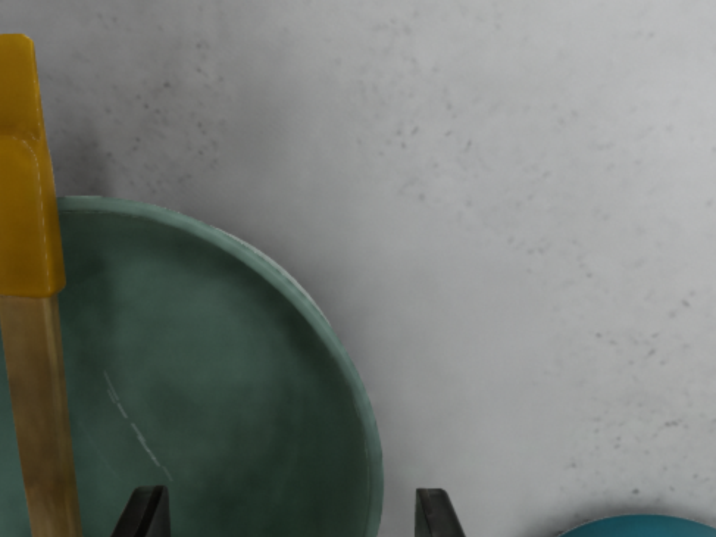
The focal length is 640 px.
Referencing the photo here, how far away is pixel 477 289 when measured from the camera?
0.258 metres

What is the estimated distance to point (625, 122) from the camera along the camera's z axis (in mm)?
235

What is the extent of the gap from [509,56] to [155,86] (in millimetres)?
135

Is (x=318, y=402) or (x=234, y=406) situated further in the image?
(x=234, y=406)

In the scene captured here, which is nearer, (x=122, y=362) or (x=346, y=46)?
(x=346, y=46)

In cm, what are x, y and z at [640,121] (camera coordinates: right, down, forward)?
(9.9, -5.2, 23.4)

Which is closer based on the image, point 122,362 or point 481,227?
point 481,227

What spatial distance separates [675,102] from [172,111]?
0.185 meters

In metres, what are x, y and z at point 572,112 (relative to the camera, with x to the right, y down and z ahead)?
(0.076, -0.056, 0.236)

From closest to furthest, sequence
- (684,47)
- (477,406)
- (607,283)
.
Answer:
(684,47)
(607,283)
(477,406)

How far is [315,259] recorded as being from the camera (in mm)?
262

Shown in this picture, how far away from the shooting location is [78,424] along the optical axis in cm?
26.6

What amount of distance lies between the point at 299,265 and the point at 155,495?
0.146 m

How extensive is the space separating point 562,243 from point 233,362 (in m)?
0.141

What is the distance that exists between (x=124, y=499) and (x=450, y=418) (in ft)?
0.464

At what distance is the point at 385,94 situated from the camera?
241mm

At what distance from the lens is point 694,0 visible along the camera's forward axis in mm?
222

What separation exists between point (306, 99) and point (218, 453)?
0.507 ft

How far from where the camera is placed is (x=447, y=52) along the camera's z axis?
0.770 ft

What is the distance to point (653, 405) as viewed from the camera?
262 millimetres

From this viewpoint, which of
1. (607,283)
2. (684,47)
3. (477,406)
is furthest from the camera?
(477,406)

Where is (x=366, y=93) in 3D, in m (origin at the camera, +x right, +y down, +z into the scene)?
(0.003, -0.066, 0.242)

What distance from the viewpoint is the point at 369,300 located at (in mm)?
264
